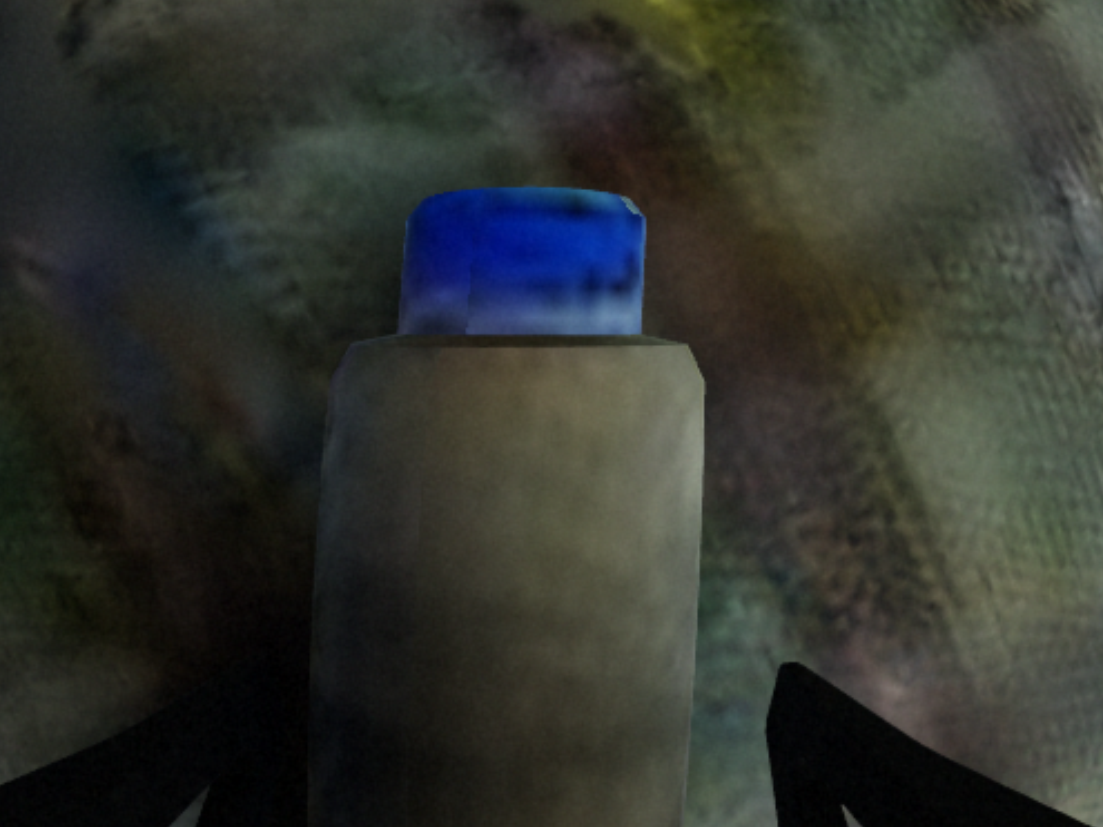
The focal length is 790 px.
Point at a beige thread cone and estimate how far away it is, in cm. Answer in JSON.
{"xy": [526, 821], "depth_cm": 8.4}
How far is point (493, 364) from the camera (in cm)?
8.7
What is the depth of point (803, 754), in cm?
9.7
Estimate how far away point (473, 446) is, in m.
0.09
